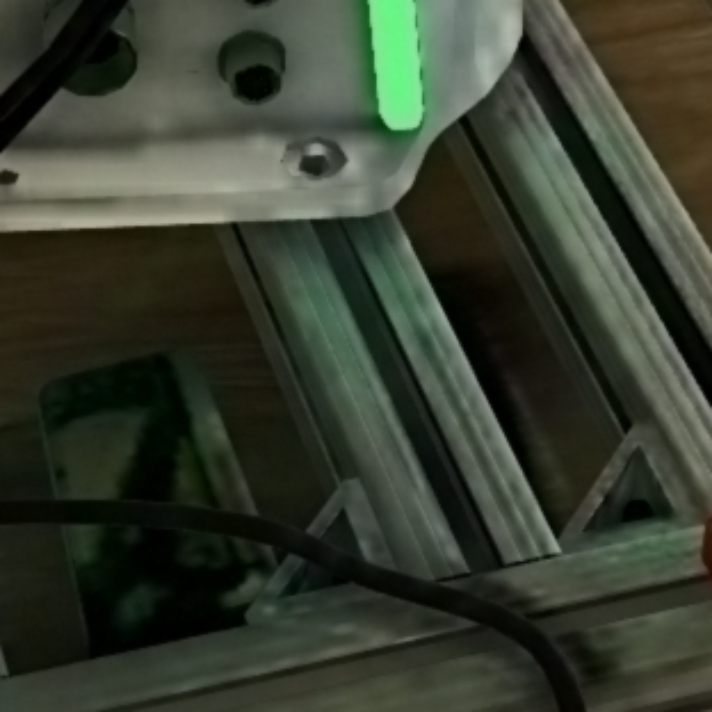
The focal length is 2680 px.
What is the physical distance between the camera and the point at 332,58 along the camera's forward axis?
68.8cm

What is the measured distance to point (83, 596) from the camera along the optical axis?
640 millimetres

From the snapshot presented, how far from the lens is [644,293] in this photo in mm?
690

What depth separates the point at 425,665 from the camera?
24.15 inches

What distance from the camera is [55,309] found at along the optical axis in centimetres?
73.5

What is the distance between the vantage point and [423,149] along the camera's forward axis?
707 mm

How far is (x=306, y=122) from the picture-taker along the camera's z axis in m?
0.700

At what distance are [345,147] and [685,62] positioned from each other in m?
0.168

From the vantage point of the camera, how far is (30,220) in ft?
2.235

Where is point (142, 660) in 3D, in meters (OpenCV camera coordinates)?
(-0.047, 0.068, 0.597)

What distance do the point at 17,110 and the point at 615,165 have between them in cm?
17.0

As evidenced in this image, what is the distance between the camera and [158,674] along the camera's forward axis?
1.949 ft

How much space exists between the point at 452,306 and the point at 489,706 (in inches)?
6.85

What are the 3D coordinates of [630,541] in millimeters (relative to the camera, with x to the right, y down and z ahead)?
(64, 44, 627)

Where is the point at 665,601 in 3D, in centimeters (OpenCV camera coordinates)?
(7.3, 5.8, 62.8)
